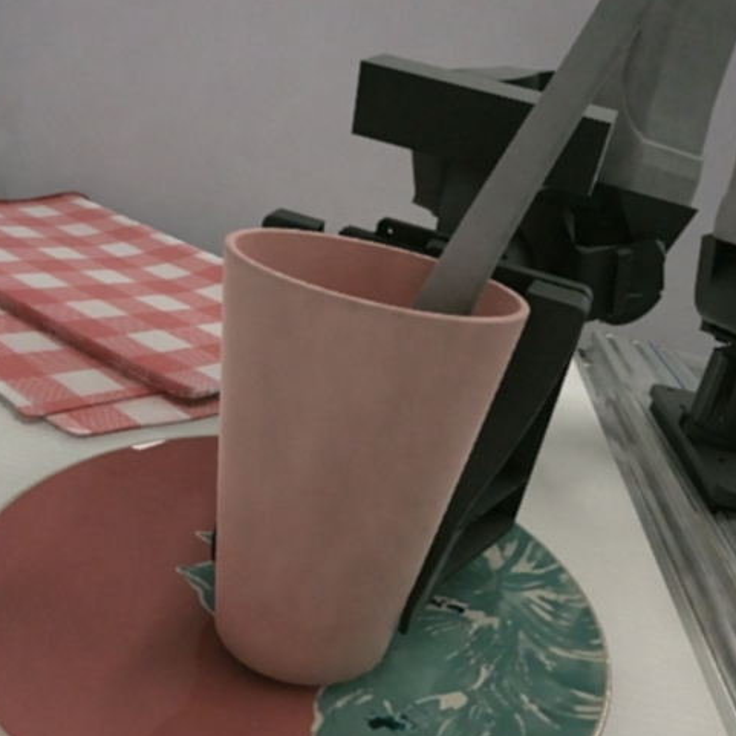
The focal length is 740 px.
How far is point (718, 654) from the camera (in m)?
0.340
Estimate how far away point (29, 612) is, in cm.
22.8
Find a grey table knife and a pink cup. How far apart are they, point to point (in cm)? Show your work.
Grey table knife: pixel (502, 213), depth: about 19.4 cm
Pink cup: pixel (329, 357), depth: about 17.8 cm
Offset in the image plane: about 5.9 cm
Depth offset = 19.4 - 17.8 = 1.6 cm
Straight-line distance = sqrt(offset in the image plane^2 + depth offset^2) = sqrt(5.9^2 + 1.6^2) = 6.1 cm
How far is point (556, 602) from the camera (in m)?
0.286
